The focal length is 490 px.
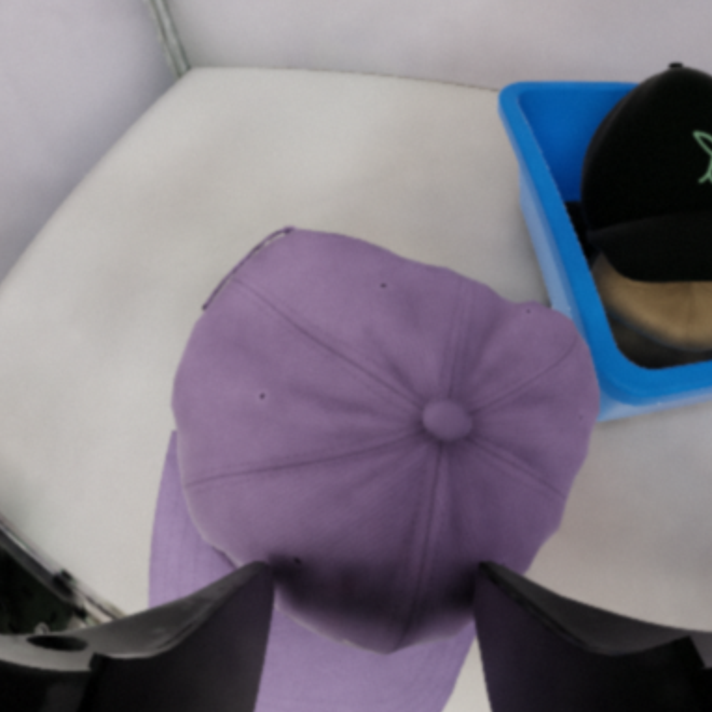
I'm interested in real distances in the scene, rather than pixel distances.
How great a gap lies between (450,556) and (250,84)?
735mm

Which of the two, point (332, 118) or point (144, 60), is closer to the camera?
point (332, 118)

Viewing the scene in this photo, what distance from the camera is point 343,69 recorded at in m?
0.671

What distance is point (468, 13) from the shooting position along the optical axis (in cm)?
51.9

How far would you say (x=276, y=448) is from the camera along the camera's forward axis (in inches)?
5.37

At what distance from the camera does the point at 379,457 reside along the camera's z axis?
127 millimetres

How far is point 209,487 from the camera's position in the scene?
13.8cm

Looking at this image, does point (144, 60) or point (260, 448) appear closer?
point (260, 448)

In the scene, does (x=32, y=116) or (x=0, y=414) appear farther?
(x=32, y=116)

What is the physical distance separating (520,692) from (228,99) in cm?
75.5

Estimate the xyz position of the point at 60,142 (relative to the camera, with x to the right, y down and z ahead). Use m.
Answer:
(-0.446, -0.307, 0.598)

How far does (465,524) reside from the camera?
120 millimetres

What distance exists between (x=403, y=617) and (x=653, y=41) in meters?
0.660

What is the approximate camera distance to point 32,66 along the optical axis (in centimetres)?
49.6

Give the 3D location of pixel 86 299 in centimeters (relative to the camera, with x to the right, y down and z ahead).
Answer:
(-30.1, -5.8, 49.3)

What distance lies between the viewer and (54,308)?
0.495m

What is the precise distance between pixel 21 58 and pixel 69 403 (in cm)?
47.5
